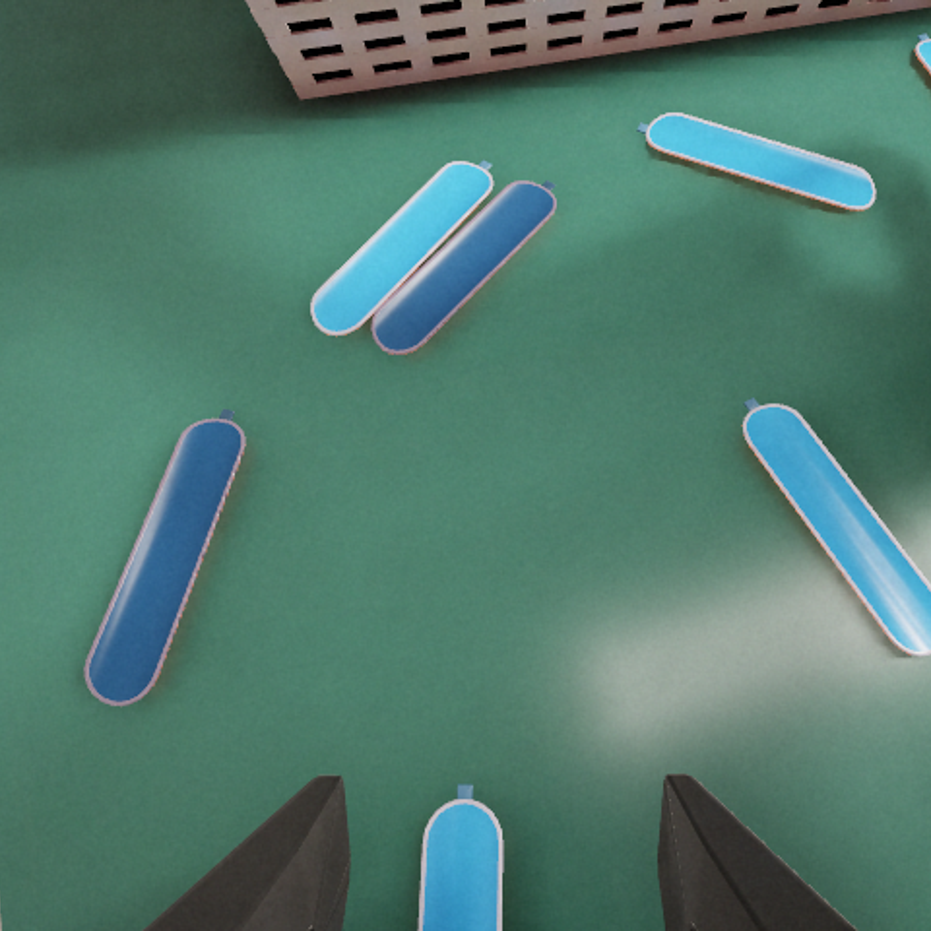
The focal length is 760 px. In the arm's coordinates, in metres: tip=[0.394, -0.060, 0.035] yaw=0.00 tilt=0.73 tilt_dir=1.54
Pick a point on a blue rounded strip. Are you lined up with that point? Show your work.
Blue rounded strip: pixel (474, 889)
Where the gripper would land if lowered vertically: (499, 803)
Offset right in the picture ~ -0.004 m
Offset up in the picture ~ -0.014 m
Picture right, in the arm's axes = (cos(yaw), sin(yaw)) = (cos(0.00), sin(0.00)) = (1.000, 0.000)
Picture up, in the arm's axes = (-sin(yaw), cos(yaw)) = (0.000, 1.000)
Move = offset right * picture right + offset up * picture up = -0.004 * (1.000, 0.000) + (-0.014) * (0.000, 1.000) = (-0.004, -0.014) m
New position = tip + move = (0.394, -0.060) + (-0.004, -0.014) = (0.390, -0.074) m
Length of the move = sqrt((-0.004)**2 + (-0.014)**2) = 0.015 m
Lined up (within 0.02 m)? 0.015 < 0.02, so yes
